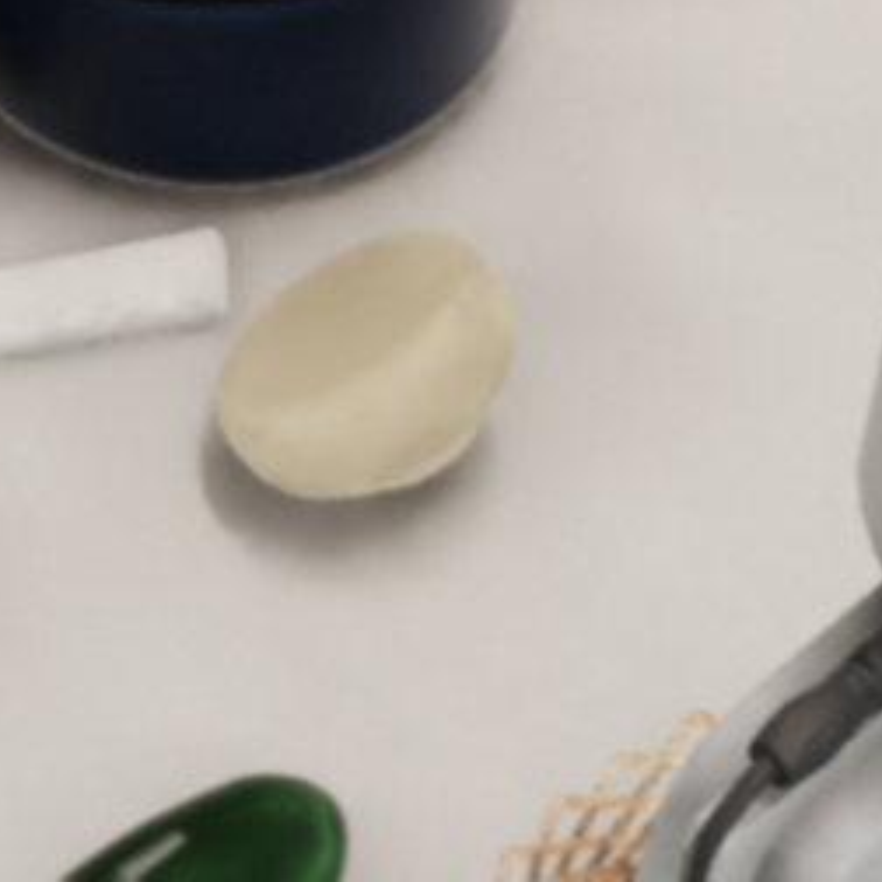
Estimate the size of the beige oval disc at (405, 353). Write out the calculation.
Real size ≈ 7.7 cm
Endpoints: (231, 441), (510, 301)
Apparent size = sqrt((510 - 231)^2 + (441 - 301)^2) = 312 px
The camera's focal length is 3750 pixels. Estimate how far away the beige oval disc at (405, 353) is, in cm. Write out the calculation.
Depth = focal length * real size / apparent size = 3750 * 7.7 / 312 = 92.5 cm
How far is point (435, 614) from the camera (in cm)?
93.2
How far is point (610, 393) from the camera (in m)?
0.980
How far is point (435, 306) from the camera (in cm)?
91.6
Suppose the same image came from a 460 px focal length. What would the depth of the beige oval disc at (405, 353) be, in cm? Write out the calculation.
Depth = focal length * real size / apparent size = 460 * 7.7 / 312 = 11.4 cm
